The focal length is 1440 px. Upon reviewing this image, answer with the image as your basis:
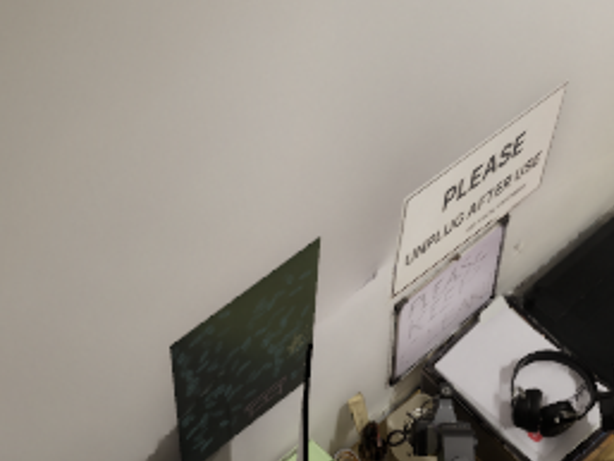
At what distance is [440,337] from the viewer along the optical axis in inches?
116.74

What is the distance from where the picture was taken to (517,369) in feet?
9.348

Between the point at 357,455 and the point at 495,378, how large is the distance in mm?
336

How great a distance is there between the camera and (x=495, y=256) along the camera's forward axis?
2.892 metres

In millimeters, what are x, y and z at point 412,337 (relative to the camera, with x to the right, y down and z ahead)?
(208, 213, 2846)

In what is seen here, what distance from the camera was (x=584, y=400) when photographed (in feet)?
9.429

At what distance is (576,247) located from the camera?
121.81 inches

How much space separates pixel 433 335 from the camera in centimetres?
292.6

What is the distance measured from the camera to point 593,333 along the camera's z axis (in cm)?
296.8

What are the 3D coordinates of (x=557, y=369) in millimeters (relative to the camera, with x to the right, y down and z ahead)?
(511, 282, 2907)

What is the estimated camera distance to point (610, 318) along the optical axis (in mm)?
2989
